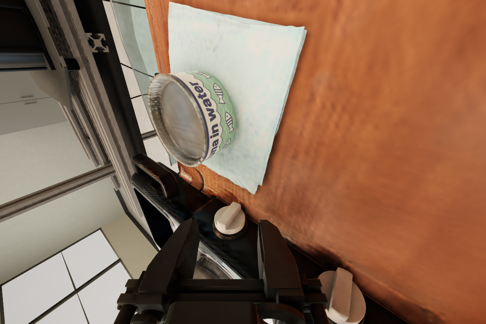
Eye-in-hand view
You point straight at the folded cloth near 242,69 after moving 1.0 cm to the right and 10.4 cm up.
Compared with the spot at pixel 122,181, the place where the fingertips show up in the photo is lower.
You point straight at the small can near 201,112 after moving 1.3 cm to the left and 8.1 cm up.
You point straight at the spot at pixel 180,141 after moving 3.9 cm to the left and 5.1 cm up.
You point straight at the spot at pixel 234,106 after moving 0.5 cm to the right and 8.1 cm up.
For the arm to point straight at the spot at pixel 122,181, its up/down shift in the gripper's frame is 8.9 cm down.
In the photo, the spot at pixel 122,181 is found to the left of the gripper.
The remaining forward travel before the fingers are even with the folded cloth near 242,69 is 2.6 cm.
